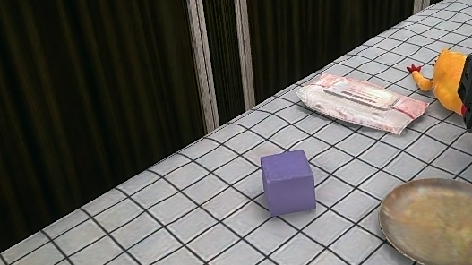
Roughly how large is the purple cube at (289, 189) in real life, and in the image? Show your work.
Real size ≈ 6.6 cm
Edge pixels: (283, 153), (294, 212)
Size in the image = √((294 - 283)² + (212 - 153)²) = 60 px
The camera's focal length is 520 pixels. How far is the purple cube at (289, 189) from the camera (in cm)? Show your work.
Depth = focal length × real size / size in the image = 520 × 6.6 / 60 = 57.2 cm
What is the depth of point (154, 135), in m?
0.936
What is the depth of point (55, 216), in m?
0.891
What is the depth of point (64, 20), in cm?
76.2
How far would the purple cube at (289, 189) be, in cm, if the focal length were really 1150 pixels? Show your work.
Depth = focal length × real size / size in the image = 1150 × 6.6 / 60 = 126.5 cm
